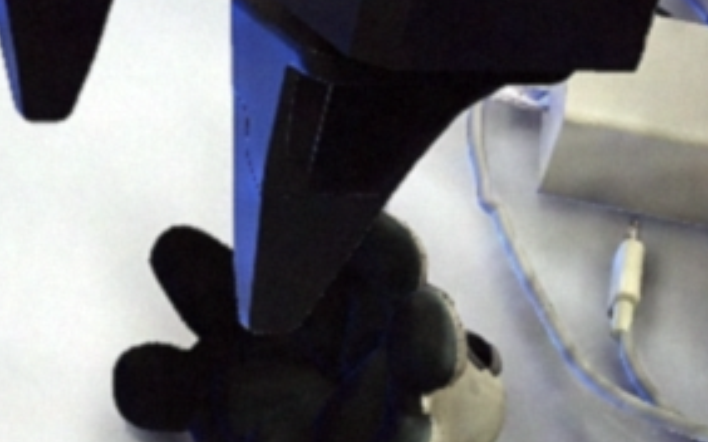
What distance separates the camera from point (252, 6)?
63.9 cm

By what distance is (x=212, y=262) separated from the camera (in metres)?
0.842

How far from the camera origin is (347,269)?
83.0 cm

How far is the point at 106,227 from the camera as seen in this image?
2.949ft

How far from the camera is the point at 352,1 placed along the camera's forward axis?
0.613 meters

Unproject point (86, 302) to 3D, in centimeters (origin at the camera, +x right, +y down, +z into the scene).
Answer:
(-6.2, 1.9, 88.2)

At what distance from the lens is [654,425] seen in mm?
890

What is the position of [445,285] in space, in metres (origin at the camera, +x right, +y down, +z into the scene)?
(0.022, 0.015, 0.908)

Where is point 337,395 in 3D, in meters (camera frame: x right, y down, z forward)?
(-0.004, 0.038, 0.824)

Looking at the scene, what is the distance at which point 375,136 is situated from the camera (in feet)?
2.189

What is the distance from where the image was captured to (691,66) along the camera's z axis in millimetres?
932

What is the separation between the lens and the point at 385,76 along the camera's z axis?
2.073 ft
